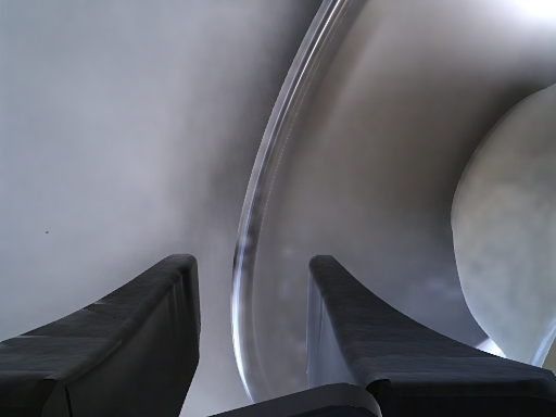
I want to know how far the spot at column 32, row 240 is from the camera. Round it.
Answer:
The camera is 10 centimetres from the spot at column 32, row 240.
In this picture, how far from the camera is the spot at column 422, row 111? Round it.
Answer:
About 14 centimetres from the camera.
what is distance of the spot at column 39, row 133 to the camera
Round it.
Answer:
Close to 9 centimetres.
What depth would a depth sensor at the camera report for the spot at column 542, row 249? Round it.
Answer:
I'd say 12 centimetres.
